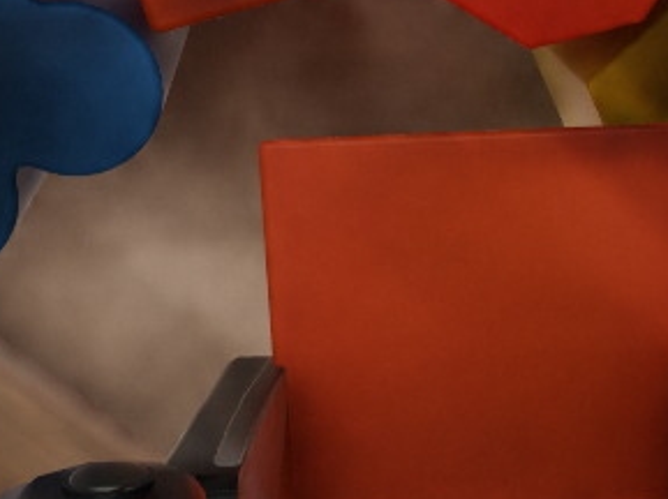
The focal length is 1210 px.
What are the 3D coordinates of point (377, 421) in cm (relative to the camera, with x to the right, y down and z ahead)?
(0.4, 1.6, 11.7)

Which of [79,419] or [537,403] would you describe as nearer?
[537,403]

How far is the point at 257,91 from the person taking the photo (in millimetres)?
180

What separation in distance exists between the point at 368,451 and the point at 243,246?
7.6 centimetres

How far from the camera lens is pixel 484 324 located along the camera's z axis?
11.3cm

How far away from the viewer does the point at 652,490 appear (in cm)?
12.1

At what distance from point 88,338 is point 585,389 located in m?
0.099

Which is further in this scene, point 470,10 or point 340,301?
point 470,10

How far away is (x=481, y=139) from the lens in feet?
0.351

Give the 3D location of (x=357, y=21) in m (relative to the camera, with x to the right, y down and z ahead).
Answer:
(0.003, -0.034, 0.177)

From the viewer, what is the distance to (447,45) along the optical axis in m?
0.179

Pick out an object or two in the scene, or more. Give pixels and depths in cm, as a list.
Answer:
- blue clover (1, 45): 11.7 cm
- orange-red block (419, 319): 11.3 cm

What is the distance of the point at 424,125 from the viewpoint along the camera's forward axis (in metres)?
0.183

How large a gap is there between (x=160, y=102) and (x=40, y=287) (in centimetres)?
7.8

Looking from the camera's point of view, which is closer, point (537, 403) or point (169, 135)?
point (537, 403)

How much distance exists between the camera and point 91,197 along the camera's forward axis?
185 millimetres

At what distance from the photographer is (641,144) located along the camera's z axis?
108 mm

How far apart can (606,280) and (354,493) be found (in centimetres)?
3.2
